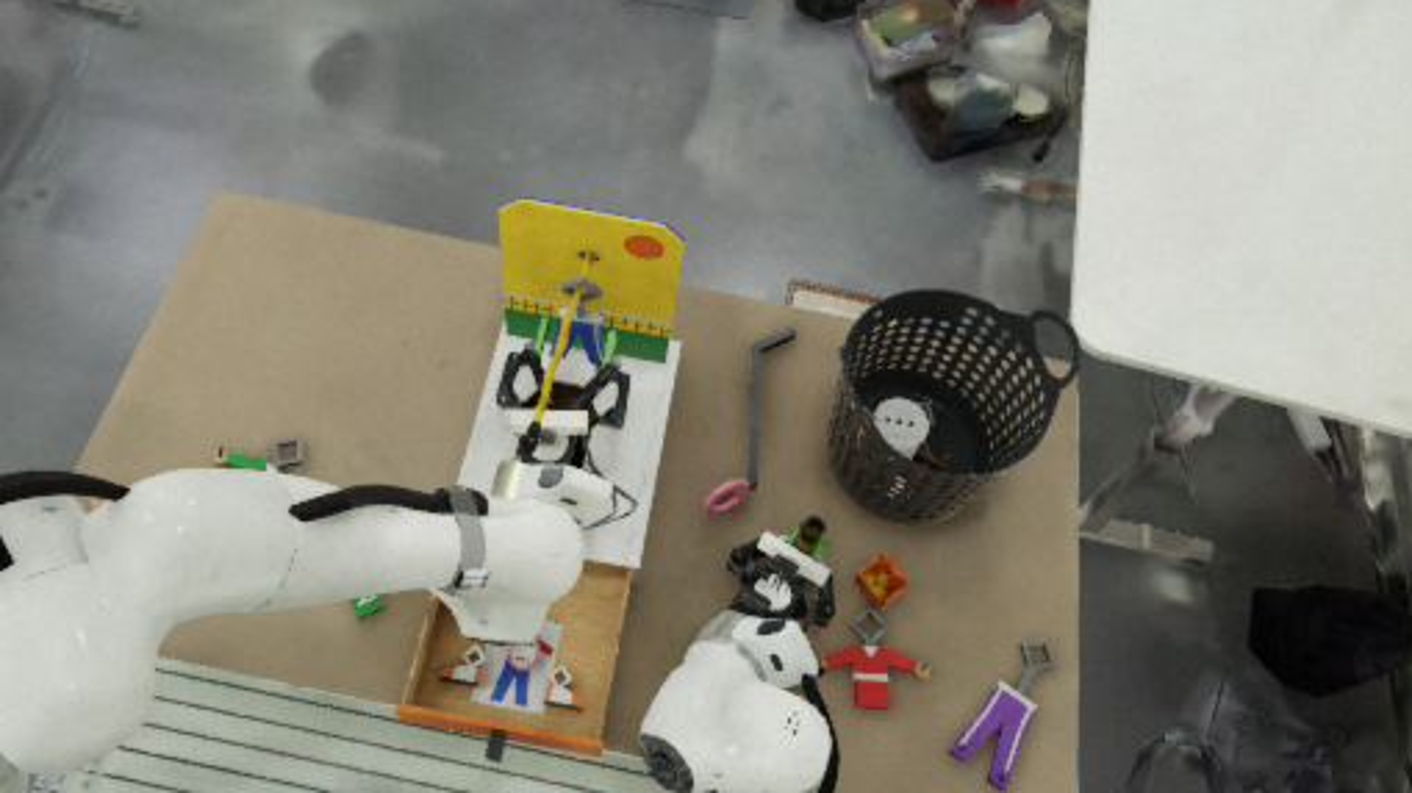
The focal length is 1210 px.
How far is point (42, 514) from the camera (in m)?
0.884
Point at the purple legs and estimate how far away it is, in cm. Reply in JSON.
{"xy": [1011, 708], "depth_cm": 137.6}
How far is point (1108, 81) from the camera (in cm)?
196.2
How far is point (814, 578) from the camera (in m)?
1.266
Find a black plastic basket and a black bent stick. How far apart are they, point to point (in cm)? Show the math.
Black plastic basket: pixel (955, 411), depth ≈ 158.2 cm
Black bent stick: pixel (755, 364), depth ≈ 158.4 cm
Offset across the image ≈ 26.8 cm
Depth offset = 158.4 - 158.2 = 0.2 cm
Distance = √(offset across the image² + depth offset²) = √(26.8² + 0.2²) = 26.8 cm
